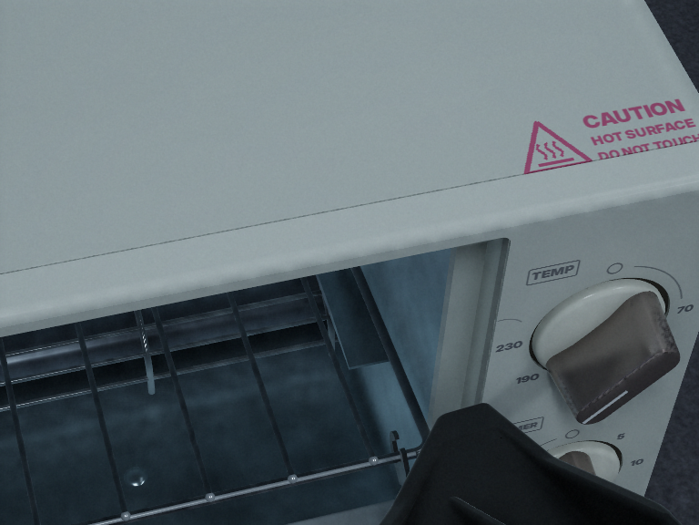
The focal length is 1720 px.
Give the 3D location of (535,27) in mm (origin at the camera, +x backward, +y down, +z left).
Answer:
(-453, -62, -49)

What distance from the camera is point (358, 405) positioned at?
572 millimetres

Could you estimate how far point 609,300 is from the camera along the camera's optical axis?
0.444 m

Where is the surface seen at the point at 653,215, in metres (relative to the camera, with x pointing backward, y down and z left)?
(-0.426, -0.012, -0.075)

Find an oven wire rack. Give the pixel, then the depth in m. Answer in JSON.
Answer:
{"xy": [130, 517], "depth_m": 0.467}

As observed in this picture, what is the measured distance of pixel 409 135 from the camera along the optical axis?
42.6 centimetres

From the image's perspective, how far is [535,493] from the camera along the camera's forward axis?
338 mm

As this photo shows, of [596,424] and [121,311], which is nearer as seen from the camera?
[121,311]

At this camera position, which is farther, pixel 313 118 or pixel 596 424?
pixel 596 424

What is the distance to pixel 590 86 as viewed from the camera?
440 millimetres

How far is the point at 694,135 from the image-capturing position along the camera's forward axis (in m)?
0.431

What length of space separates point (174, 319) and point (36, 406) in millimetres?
54

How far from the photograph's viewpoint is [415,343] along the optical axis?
0.497 metres

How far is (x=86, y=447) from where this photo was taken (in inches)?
21.91

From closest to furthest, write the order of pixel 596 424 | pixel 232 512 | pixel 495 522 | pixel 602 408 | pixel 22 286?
pixel 495 522 → pixel 22 286 → pixel 602 408 → pixel 596 424 → pixel 232 512

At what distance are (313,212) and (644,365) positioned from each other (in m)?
0.096

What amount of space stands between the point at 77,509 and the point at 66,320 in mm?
164

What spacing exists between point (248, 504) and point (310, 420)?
3.8 centimetres
